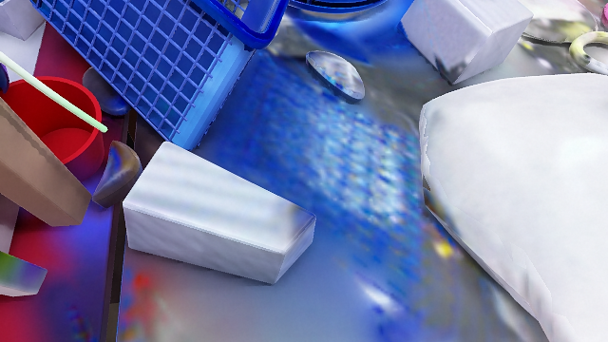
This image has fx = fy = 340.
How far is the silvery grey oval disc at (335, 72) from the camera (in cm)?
43.9
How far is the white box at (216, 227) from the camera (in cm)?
26.5
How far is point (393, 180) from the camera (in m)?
0.398
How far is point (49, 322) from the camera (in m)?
0.275
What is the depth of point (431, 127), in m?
0.381
